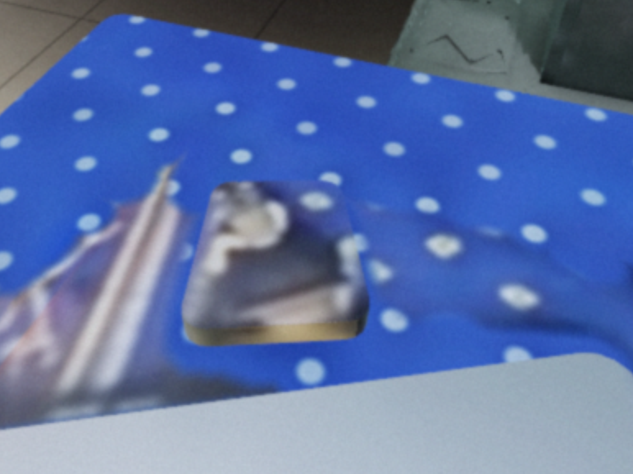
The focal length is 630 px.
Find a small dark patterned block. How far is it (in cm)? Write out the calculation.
Position in the image: (310, 271)
Edges: (193, 263), (360, 263)
Size in the image = 360 - 193 = 167 px
True size ≈ 4.3 cm
Depth = focal length · true size / size in the image = 630 · 4.3 / 167 = 16.2 cm
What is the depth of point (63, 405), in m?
0.143
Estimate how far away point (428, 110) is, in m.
0.219
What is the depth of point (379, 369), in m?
0.148
